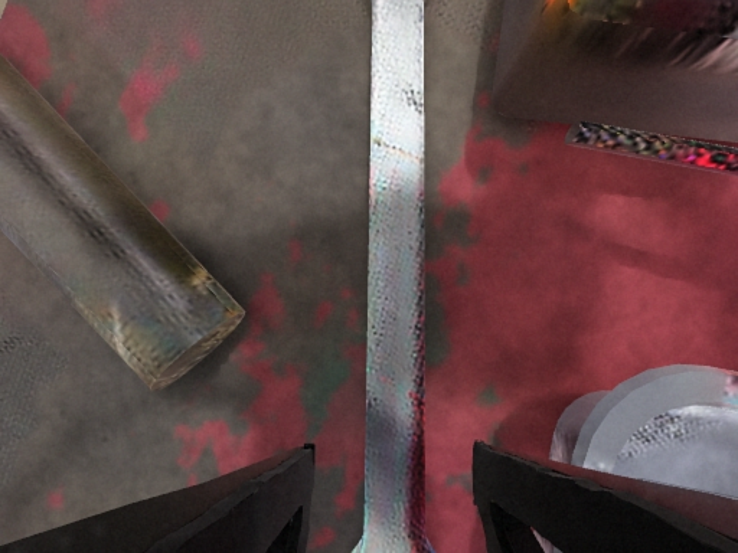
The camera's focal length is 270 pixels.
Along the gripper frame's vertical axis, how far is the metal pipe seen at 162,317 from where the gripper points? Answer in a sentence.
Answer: The up/down offset of the metal pipe seen at 162,317 from the tool axis, in the gripper's own frame, is 3.8cm up.
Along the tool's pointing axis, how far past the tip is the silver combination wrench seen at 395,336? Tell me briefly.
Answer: Approx. 3.8cm.
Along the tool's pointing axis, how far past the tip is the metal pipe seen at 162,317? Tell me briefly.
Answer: Approx. 1.8cm.
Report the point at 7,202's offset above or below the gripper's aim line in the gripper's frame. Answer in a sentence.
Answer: The up/down move of the end effector in its own frame that lines it up with the point at 7,202 is 7.7cm up.
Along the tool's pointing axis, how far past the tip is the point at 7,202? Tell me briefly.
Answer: Approx. 1.6cm.
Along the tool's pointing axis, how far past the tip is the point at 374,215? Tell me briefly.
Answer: Approx. 3.6cm.
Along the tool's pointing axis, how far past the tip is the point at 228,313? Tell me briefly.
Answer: Approx. 2.8cm.
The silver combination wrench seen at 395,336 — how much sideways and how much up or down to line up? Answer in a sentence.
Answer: The offset is 0.5cm to the right and 2.8cm up.
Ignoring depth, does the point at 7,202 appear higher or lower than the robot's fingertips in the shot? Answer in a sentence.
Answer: In the shot, the point at 7,202 appears higher than the robot's fingertips.
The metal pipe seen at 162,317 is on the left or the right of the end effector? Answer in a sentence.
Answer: It's left for the metal pipe seen at 162,317.
